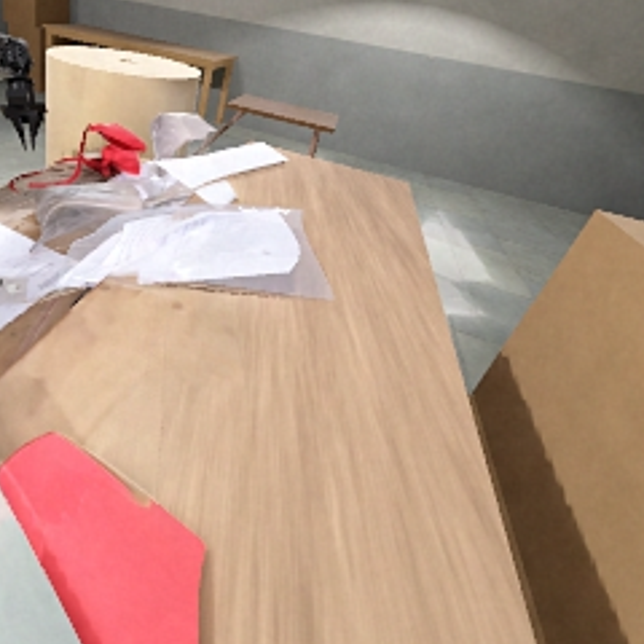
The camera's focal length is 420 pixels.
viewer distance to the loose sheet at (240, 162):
32.9 inches
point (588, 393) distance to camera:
25.0 inches
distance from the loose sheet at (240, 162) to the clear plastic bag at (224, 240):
15.0 inches
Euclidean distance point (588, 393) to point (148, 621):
21.2 inches
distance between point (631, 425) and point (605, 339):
4.0 inches
